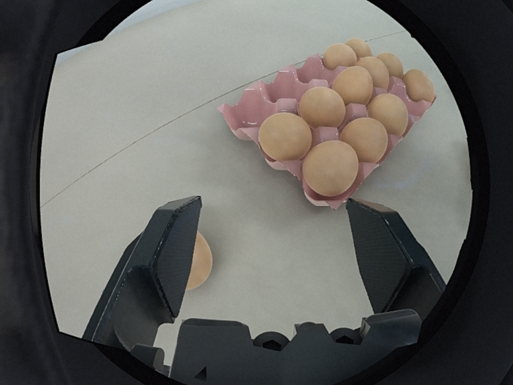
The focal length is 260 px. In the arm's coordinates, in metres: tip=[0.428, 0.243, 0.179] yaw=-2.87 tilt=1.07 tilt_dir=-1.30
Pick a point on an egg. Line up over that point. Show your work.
Egg: at (335, 164)
Spot straight below the gripper: (267, 259)
Gap right in the image ≈ 0.045 m
Gap up in the image ≈ 0.051 m
Image right, in the arm's axes = (cos(yaw), sin(yaw)) = (cos(-2.87), sin(-2.87)) = (-0.963, -0.268)
Image up, in the arm's axes = (-sin(yaw), cos(yaw)) = (0.268, -0.963)
Move = gap right × image right + gap up × image up = 0.045 × (-0.963, -0.268) + 0.051 × (0.268, -0.963) = (-0.030, -0.061) m
Target = tip + move = (0.428, 0.243) + (-0.030, -0.061) = (0.398, 0.182) m
Length of the move = √((-0.030)² + (-0.061)²) = 0.068 m
Lined up before the move (within 0.02 m)? 0.068 ≥ 0.02, so no
